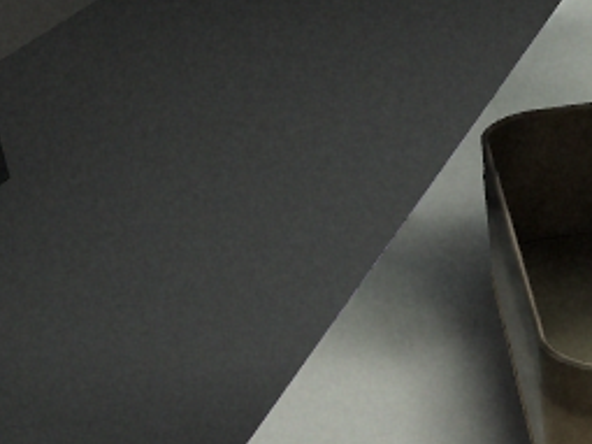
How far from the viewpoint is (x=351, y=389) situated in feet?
1.51

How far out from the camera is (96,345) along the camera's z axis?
2.14 meters

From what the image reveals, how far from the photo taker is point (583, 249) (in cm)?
51.5

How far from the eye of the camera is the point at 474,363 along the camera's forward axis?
46.2 centimetres

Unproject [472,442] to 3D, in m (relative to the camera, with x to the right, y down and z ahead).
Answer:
(0.052, 0.066, 0.421)

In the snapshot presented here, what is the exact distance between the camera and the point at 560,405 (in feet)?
1.17

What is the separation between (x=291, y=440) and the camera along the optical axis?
438mm

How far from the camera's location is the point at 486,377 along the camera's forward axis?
0.45 metres

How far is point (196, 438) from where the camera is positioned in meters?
1.86

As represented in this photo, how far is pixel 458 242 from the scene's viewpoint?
54.5cm
